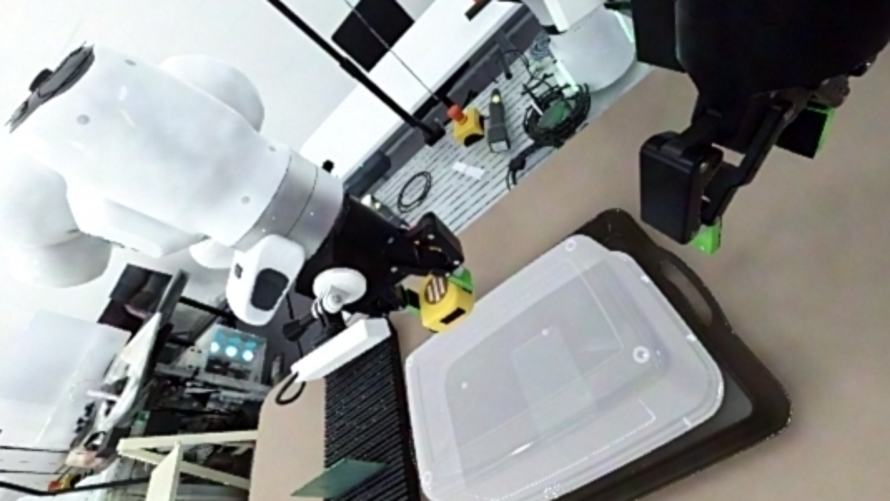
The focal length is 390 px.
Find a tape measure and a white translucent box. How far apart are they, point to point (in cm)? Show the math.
Tape measure: at (448, 307), depth ≈ 40.4 cm
White translucent box: at (489, 405), depth ≈ 39.9 cm
Gap in the image plane ≈ 10.8 cm
Depth gap = 40.4 − 39.9 = 0.5 cm
Straight-line distance = √(gap in the image plane² + depth gap²) = √(10.8² + 0.5²) = 10.8 cm
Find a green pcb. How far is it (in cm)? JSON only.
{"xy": [333, 485], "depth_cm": 55.8}
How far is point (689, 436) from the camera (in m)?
0.365
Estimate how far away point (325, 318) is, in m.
0.280
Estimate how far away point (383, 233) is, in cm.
34.1
